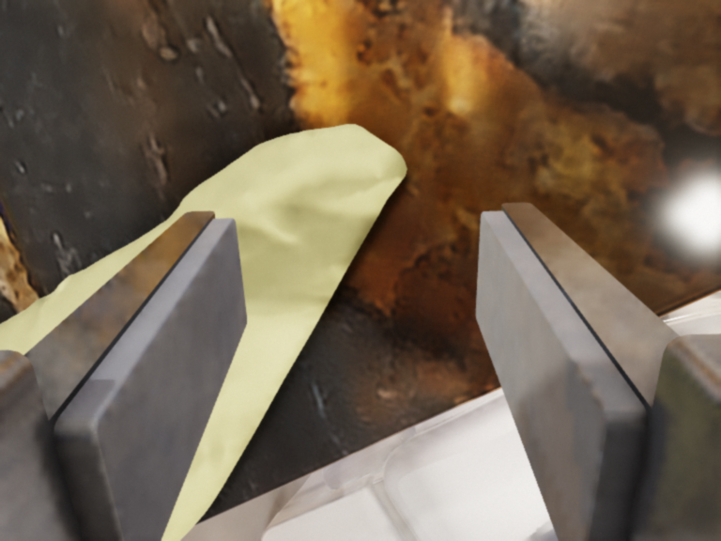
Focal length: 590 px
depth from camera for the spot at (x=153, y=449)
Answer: 0.052 m
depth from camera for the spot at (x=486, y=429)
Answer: 0.590 m
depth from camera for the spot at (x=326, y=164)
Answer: 0.173 m
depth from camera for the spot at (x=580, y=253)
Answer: 0.066 m
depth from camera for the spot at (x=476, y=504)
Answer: 0.609 m
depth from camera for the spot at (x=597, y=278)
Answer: 0.060 m
